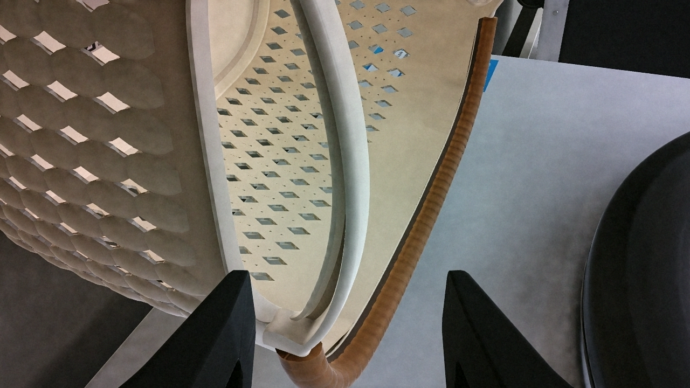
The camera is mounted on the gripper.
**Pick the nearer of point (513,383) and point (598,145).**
Point (513,383) is nearer the lens.

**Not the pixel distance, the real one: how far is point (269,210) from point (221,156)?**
Somewhere around 15.8 cm.

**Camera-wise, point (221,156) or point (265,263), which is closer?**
That would be point (221,156).

